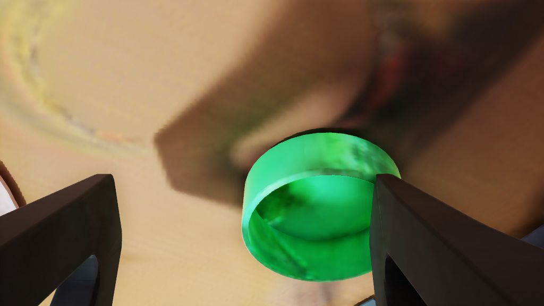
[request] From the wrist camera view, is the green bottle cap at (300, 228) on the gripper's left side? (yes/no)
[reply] No.
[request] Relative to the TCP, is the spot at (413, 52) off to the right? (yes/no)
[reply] Yes.
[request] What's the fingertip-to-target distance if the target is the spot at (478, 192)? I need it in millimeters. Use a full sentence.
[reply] The spot at (478, 192) is located 46 millimeters from the end effector's fingertips.
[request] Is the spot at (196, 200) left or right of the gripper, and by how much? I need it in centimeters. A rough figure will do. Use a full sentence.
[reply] Measured left/right from the fingertips, the spot at (196, 200) sits 1 centimeter left.
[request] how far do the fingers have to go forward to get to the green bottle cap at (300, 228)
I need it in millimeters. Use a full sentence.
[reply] The gripper's remaining advance to be level with the green bottle cap at (300, 228) is 12 millimeters.
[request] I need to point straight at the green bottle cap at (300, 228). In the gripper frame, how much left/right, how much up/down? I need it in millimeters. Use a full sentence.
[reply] The sideways and vertical offset from the gripper's axis to the green bottle cap at (300, 228) is 10 millimeters right and 14 millimeters down.
